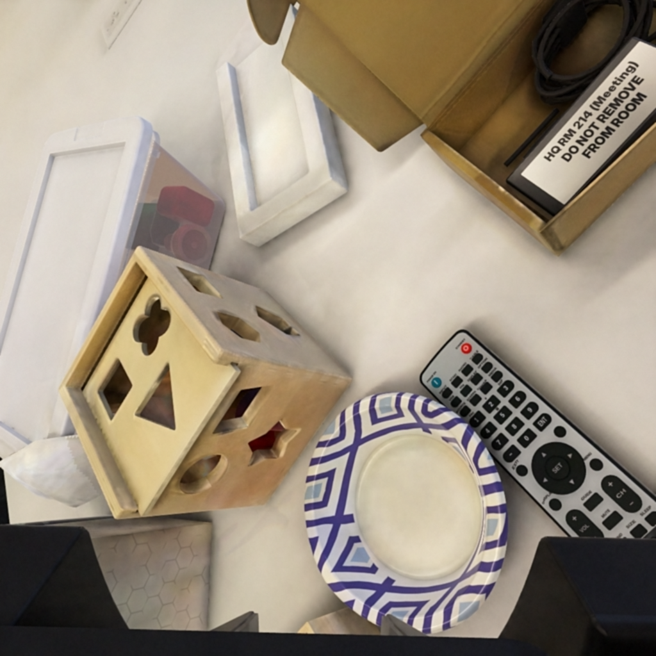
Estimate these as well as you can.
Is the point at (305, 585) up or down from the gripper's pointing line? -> For pointing at the point at (305, 585), the required vertical shift in the end effector's frame is down.
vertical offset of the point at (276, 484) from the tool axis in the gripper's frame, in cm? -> For the arm to point straight at the point at (276, 484), its up/down shift in gripper coordinates is 15.4 centimeters down.
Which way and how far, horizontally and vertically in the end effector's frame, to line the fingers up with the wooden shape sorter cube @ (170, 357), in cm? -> To center the wooden shape sorter cube @ (170, 357) on the tool axis, the gripper moves 11.0 centimeters to the left and 2.1 centimeters down.
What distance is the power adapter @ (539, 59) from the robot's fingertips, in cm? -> The separation between the fingertips and the power adapter @ (539, 59) measures 35.6 centimeters.
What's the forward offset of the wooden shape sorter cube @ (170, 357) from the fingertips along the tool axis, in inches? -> The approach depth from the fingertips to the wooden shape sorter cube @ (170, 357) is about 9.0 inches.
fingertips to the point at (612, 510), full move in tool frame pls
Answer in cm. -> In the end effector's own frame, reaching the point at (612, 510) takes a move of 15.4 centimeters to the right, 6.4 centimeters down and 12.7 centimeters forward.
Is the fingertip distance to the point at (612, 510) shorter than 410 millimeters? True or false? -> true
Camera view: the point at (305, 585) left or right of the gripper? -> Horizontally, the point at (305, 585) is offset from the gripper to the left.
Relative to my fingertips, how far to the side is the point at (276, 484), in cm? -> Measured left/right from the fingertips, the point at (276, 484) sits 4.5 centimeters to the left.
